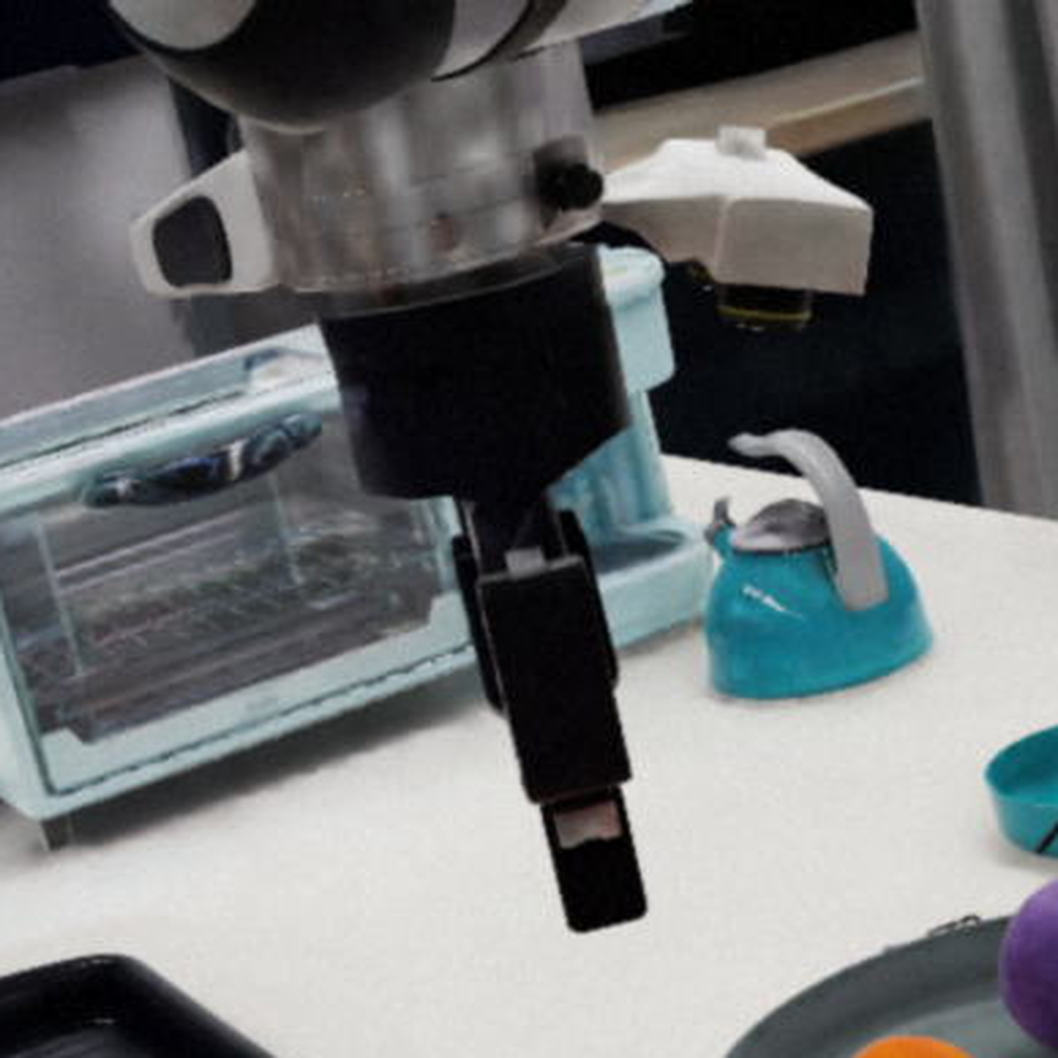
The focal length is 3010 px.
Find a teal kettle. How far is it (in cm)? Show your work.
Pixel: (813, 647)
Opposite edges: (719, 565), (908, 565)
Size in pixels = 908 - 719 = 189 px
Actual size: about 10.0 cm
Depth = focal length * actual size / size in pixels = 3010 * 10.0 / 189 = 159.3 cm
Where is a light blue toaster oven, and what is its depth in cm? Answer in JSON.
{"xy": [129, 524], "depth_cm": 155.0}
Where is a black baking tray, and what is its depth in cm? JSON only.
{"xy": [104, 1053], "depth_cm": 130.6}
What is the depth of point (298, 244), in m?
0.738
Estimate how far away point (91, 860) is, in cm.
157.0
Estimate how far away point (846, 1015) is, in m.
1.126
